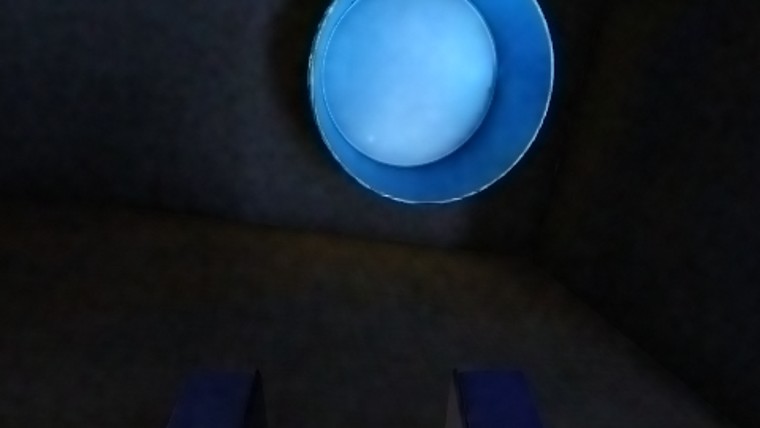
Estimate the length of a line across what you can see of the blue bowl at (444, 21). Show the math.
True span: about 11.7 cm
Edge pixels: (310, 73), (553, 73)
Apparent span = 553 - 310 = 243 px
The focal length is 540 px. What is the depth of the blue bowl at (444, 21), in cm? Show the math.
Distance = focal length * true span / apparent span = 540 * 11.7 / 243 = 26.0 cm
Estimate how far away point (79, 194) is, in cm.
28.7
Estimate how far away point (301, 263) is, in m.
0.26
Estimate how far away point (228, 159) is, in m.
0.29
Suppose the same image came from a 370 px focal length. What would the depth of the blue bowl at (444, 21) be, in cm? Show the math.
Distance = focal length * true span / apparent span = 370 * 11.7 / 243 = 17.8 cm
